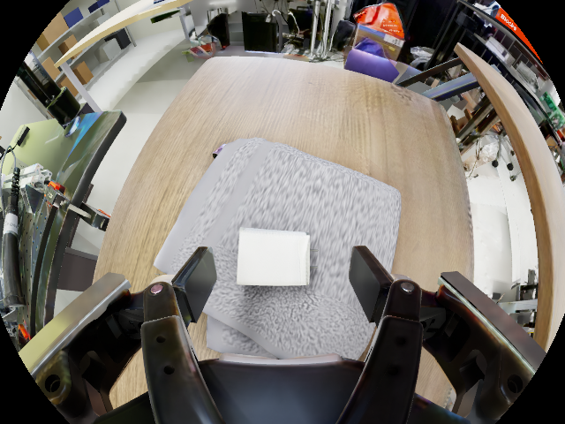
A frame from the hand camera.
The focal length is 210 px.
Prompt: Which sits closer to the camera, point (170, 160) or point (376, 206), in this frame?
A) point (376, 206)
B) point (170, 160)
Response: A) point (376, 206)

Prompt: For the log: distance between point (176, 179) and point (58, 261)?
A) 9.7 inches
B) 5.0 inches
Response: A) 9.7 inches

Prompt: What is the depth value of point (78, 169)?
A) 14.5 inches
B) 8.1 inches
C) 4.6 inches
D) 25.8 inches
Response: B) 8.1 inches

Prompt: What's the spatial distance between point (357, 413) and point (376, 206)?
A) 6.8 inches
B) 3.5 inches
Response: A) 6.8 inches

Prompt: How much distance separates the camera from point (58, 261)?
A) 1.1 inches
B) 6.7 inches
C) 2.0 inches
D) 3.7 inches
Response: B) 6.7 inches

